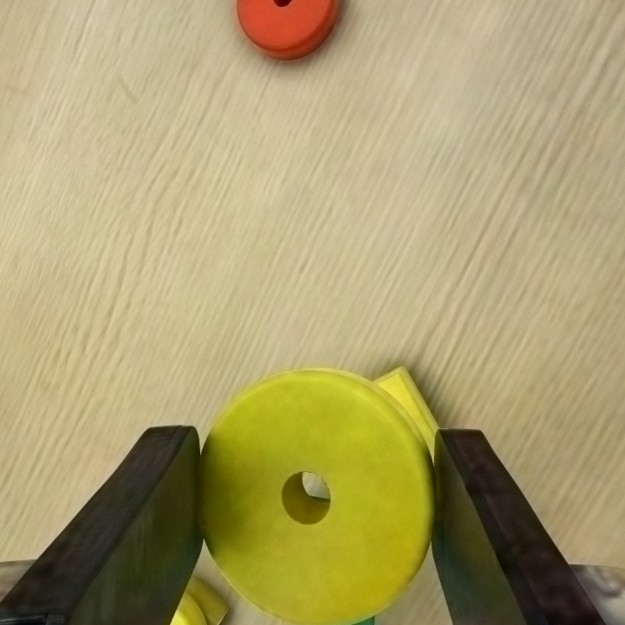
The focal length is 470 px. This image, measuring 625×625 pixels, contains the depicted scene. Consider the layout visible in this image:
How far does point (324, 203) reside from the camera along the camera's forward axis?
0.175 metres

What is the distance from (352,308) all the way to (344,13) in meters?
0.108

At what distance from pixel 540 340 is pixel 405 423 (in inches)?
4.26

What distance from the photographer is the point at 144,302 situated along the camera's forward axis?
0.201 metres

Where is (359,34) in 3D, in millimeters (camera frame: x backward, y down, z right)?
(-167, -101, 17)

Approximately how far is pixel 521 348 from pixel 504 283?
2.3 centimetres

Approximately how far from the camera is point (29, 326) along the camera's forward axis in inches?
8.65

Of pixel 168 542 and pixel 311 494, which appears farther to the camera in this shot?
pixel 311 494

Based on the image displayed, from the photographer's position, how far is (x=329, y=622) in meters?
0.067

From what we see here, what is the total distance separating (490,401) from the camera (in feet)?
0.525

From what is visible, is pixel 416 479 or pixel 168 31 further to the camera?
pixel 168 31

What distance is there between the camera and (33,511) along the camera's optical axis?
8.82 inches

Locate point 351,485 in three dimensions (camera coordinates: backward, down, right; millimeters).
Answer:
(-68, 25, 6)

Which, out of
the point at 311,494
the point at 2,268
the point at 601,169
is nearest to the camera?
the point at 601,169

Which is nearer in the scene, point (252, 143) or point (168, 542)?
point (168, 542)

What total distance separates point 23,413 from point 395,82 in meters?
0.215

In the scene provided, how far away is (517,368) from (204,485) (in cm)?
12.0

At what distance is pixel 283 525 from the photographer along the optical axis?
70 millimetres

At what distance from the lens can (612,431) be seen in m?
0.149

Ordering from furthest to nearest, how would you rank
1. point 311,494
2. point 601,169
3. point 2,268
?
point 2,268
point 311,494
point 601,169

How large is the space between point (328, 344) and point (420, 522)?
11.4 centimetres

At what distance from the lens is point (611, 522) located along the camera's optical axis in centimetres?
15.0

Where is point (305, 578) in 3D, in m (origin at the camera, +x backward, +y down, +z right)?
(-0.069, 0.038, -0.001)
